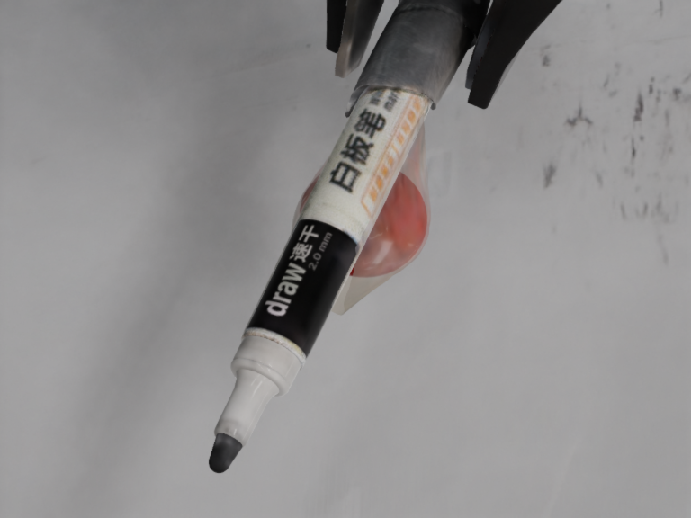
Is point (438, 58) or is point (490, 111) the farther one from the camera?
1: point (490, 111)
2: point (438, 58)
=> 1: point (490, 111)
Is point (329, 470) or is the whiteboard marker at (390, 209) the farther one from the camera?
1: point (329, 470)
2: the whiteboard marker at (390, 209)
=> 1: point (329, 470)
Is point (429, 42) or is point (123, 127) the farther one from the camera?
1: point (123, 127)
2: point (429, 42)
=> 1: point (123, 127)
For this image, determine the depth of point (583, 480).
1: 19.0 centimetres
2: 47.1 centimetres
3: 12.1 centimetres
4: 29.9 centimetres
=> 2: 47.1 centimetres
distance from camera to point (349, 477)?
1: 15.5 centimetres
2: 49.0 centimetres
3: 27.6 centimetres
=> 2: 49.0 centimetres
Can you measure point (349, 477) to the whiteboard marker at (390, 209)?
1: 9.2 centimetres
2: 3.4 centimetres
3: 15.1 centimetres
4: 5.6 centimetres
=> 1: 9.2 centimetres
